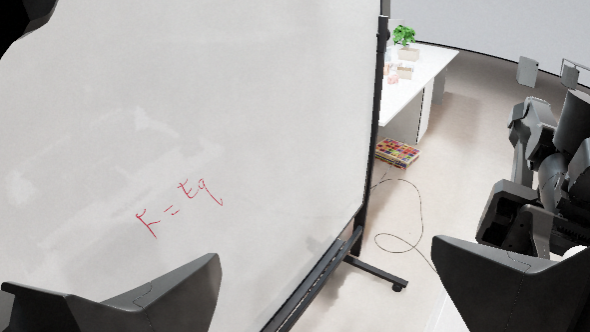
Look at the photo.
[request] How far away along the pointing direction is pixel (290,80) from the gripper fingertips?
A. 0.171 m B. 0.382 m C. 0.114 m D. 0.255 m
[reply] B
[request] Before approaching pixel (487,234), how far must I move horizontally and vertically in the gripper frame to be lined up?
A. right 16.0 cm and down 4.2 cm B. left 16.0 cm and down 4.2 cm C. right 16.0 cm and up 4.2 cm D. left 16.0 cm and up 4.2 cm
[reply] A
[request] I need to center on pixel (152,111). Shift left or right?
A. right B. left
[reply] B
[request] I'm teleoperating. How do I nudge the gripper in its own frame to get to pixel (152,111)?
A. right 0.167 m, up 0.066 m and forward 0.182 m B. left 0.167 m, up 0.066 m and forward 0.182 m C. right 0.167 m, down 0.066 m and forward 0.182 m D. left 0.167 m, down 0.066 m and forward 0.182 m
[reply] B
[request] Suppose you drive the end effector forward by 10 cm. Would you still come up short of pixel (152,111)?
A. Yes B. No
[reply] A
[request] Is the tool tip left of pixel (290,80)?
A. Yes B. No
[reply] B
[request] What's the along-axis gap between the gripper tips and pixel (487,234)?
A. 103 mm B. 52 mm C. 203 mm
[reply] A
